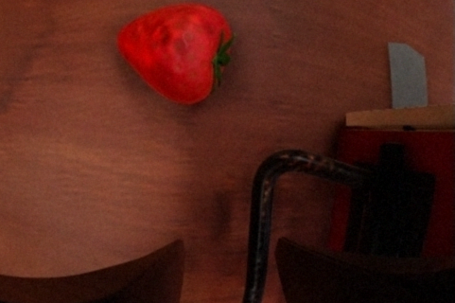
Measured only along the gripper's pointing direction, how far away from the fingertips is the red strawberry in millimetres?
10 mm more.

Which way is the red strawberry, left or right of the gripper jaws?
Left!

